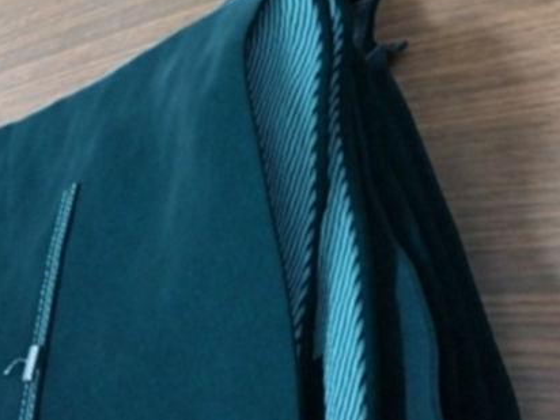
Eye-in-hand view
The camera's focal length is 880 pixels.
Q1. Give the range difference of the spot at pixel [403, 30] relative to the spot at pixel [127, 291]. Tell me briefly.
A1. My estimate is 56 millimeters.

Q2. Give the range difference of the spot at pixel [6, 26] relative to the spot at pixel [366, 125]. Tell me briefly.
A2. My estimate is 265 millimeters.

Q3. Give the range difference of the spot at pixel [458, 6] relative to the spot at pixel [454, 227]. Tell me briefly.
A3. My estimate is 66 millimeters.

